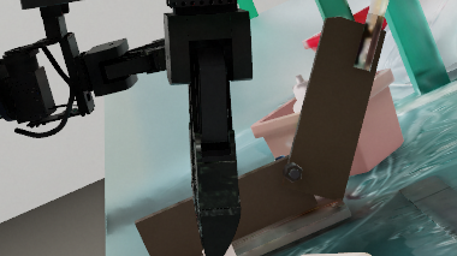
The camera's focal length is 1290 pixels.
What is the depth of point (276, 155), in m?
1.423
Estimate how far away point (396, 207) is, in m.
1.191
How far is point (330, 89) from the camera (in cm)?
125.2
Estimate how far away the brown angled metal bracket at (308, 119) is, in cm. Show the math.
True span ~ 22.4 cm
Edge pixels: (285, 244), (329, 16)
Span in the image = sqrt((329 - 285)**2 + (244 - 16)**2) = 232 px
Distance = focal length * true span / span in the image = 1290 * 22.4 / 232 = 124.6 cm
